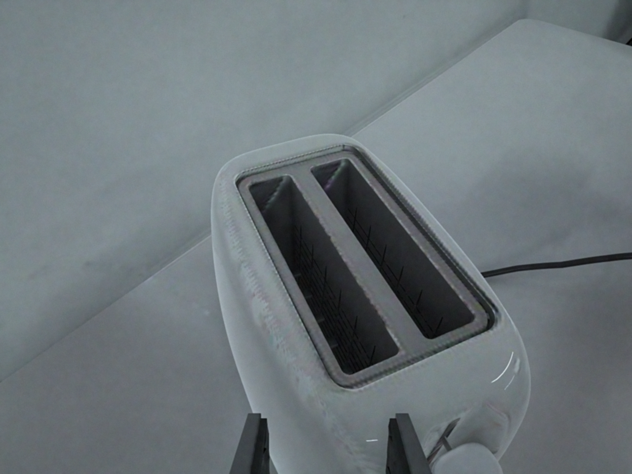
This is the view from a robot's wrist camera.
**What distance separates point (352, 400) from the camera?**
17.8 centimeters.

**Please report the distance between the lens and the black power cord at (608, 258).**
36.3 centimeters.

**How much distance separates the camera from point (521, 149)?**
56.3 centimeters.

